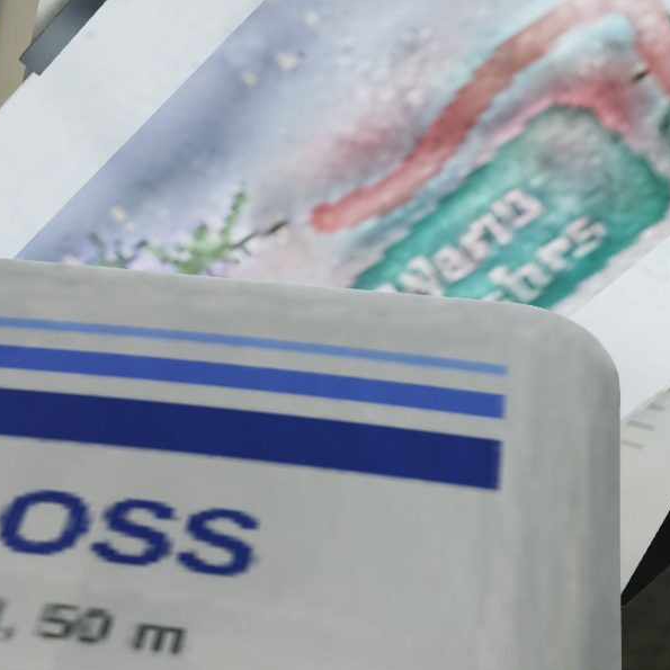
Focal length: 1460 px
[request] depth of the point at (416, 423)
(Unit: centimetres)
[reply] Depth: 6.8 centimetres.
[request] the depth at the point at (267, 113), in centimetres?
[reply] Looks like 23.4 centimetres.
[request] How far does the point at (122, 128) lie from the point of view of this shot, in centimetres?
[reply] It's about 23.5 centimetres away.
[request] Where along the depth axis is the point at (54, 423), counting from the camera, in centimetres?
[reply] Estimated at 6.7 centimetres.
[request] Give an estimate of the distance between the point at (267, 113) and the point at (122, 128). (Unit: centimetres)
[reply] Somewhere around 2.4 centimetres.
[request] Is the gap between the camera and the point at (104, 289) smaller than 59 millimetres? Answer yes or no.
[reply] No.
